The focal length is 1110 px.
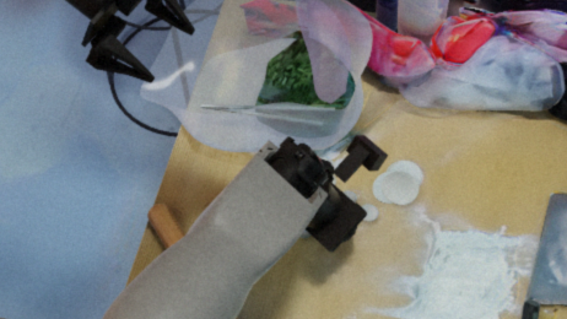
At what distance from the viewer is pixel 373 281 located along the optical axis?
1428mm

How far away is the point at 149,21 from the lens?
2.68 metres

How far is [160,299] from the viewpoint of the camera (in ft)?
3.38

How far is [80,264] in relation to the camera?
231.1 centimetres

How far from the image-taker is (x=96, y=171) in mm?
2445

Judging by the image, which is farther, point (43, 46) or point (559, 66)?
point (43, 46)

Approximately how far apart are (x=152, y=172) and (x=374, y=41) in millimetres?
975

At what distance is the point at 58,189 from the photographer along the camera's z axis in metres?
2.42

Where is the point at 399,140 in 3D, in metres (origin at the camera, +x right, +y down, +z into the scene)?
(0.162, -0.027, 1.555)

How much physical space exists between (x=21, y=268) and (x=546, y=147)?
3.994ft

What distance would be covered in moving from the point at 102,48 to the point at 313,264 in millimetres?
385

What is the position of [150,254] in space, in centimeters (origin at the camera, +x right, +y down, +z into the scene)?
(-17.5, 12.5, 146.5)

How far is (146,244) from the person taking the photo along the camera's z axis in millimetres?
1474

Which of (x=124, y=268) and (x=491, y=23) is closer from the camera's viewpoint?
(x=491, y=23)

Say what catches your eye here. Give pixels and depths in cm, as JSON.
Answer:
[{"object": "cleaver", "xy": [563, 265], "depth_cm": 142.3}, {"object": "milky plastic bag", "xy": [498, 64], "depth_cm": 154.6}, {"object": "small white dough disc", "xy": [399, 187], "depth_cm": 150.2}, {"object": "red plastic bag", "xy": [411, 55], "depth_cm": 156.1}]

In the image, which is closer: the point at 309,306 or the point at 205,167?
the point at 309,306

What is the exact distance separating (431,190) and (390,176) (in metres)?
0.06

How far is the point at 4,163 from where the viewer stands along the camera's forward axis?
8.094 ft
